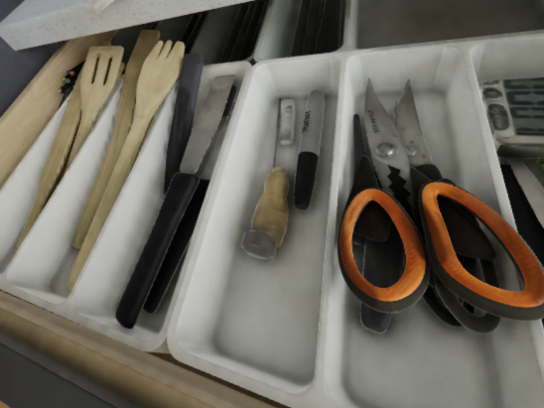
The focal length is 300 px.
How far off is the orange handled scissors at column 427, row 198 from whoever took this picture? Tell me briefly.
Maybe 21.3 centimeters.
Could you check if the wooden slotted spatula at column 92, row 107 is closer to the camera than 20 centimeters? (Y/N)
N
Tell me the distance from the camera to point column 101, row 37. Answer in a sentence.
Its depth is about 43.5 centimeters.
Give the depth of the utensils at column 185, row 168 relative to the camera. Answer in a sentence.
It's 28.8 centimeters away.
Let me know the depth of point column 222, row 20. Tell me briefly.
Roughly 41.7 centimeters.
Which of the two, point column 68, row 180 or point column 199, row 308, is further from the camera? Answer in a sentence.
The farther one is point column 68, row 180.
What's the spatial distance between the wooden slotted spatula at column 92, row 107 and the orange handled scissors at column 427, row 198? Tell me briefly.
Close to 37.6 centimeters.
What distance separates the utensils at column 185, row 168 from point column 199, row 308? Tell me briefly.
12.4 centimeters or so.
